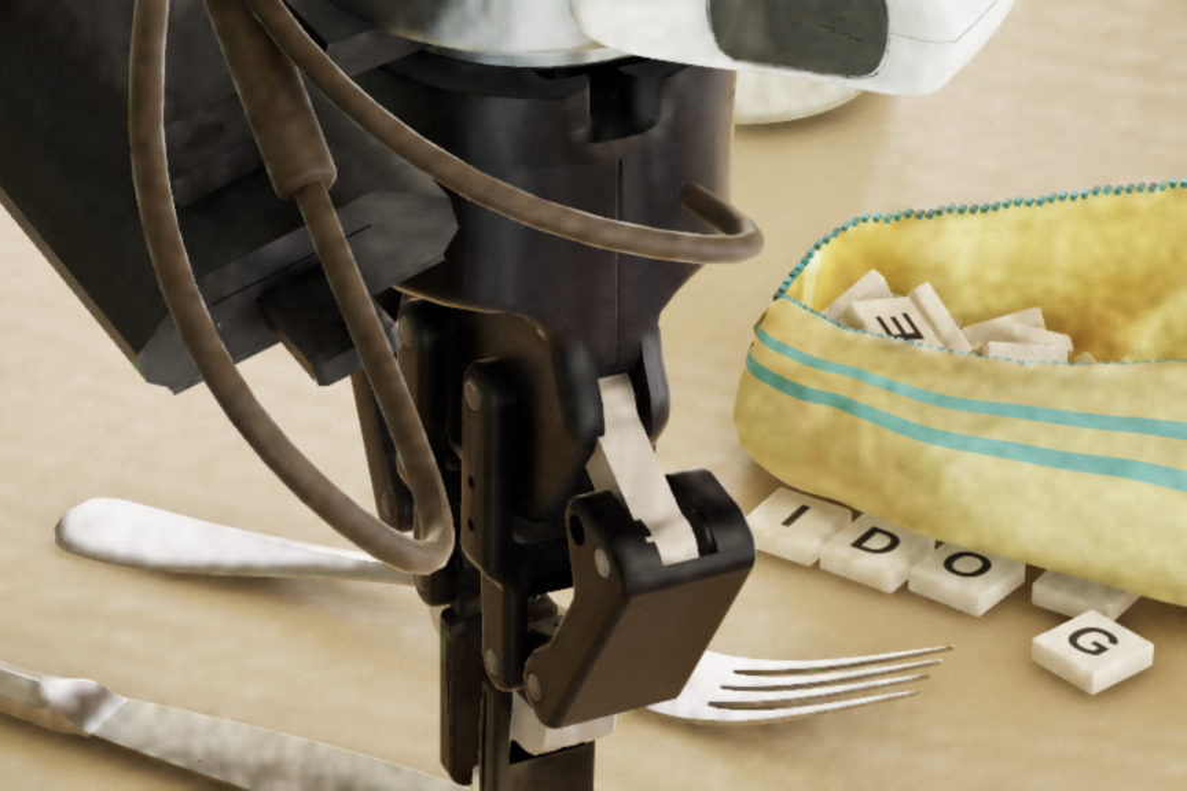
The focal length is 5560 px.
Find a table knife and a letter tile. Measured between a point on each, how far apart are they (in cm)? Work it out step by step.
Table knife: at (274, 771), depth: about 115.3 cm
Letter tile: at (1086, 663), depth: about 118.5 cm
Difference across the image: about 17.3 cm
Depth difference = 118.5 - 115.3 = 3.2 cm
Straight-line distance = sqrt(difference across the image^2 + depth difference^2) = sqrt(17.3^2 + 3.2^2) = 17.6 cm
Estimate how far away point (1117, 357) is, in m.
1.28
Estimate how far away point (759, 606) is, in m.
1.22
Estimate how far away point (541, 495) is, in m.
1.01
